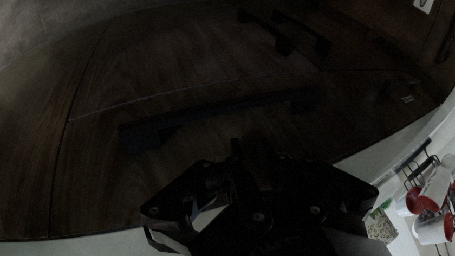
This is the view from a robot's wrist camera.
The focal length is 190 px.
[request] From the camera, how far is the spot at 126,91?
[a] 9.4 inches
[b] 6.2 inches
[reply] [a] 9.4 inches
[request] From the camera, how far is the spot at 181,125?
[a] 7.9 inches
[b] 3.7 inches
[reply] [a] 7.9 inches
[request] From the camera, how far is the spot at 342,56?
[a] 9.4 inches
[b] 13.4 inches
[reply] [b] 13.4 inches
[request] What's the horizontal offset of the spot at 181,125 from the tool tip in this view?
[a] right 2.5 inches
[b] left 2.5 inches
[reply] [b] left 2.5 inches
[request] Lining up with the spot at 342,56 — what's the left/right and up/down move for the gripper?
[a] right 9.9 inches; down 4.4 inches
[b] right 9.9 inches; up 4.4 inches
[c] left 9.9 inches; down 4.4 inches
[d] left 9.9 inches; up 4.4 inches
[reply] [b] right 9.9 inches; up 4.4 inches
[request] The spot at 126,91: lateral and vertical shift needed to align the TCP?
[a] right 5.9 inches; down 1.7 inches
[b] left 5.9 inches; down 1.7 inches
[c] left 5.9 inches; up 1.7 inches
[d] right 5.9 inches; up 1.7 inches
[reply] [c] left 5.9 inches; up 1.7 inches
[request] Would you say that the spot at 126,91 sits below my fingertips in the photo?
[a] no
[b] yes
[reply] [a] no
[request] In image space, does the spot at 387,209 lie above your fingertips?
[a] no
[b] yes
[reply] [a] no
